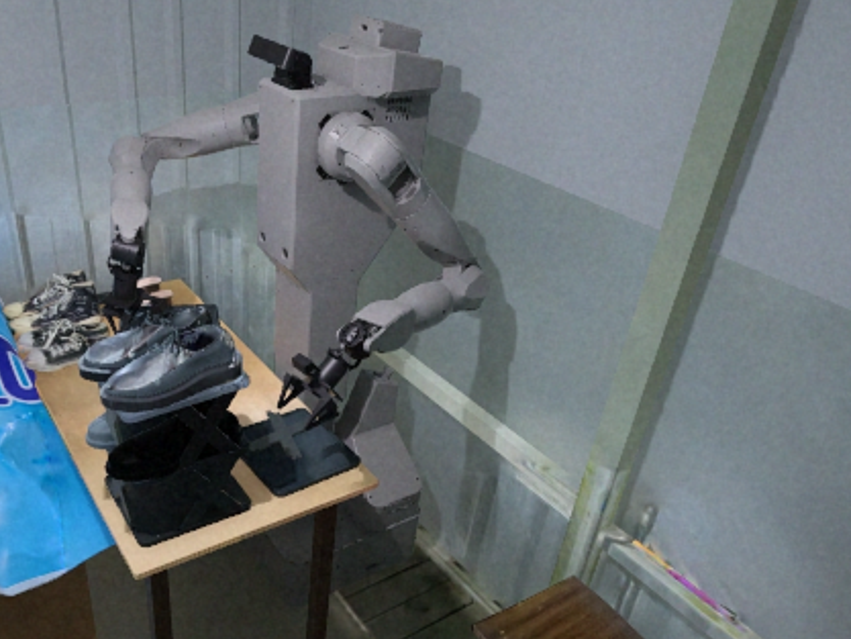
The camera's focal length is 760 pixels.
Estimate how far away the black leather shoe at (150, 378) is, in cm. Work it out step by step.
True size ≈ 27.7 cm
Opposite edges: (100, 398), (234, 346)
Apparent size = √((234 − 100)² + (398 − 346)²) = 144 px
Depth = focal length × true size / apparent size = 760 × 27.7 / 144 = 146.2 cm
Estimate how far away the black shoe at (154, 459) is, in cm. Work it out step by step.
True size ≈ 10.1 cm
Opposite edges: (141, 433), (163, 477)
Apparent size = √((163 − 141)² + (477 − 433)²) = 49 px
Depth = focal length × true size / apparent size = 760 × 10.1 / 49 = 156.7 cm
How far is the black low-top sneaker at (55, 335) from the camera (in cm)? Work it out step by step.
True size ≈ 26.6 cm
Opposite edges: (16, 344), (107, 324)
Apparent size = √((107 − 16)² + (344 − 324)²) = 93 px
Depth = focal length × true size / apparent size = 760 × 26.6 / 93 = 217.4 cm
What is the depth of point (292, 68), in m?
1.641
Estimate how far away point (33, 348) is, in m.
2.184
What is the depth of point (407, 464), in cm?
243.3
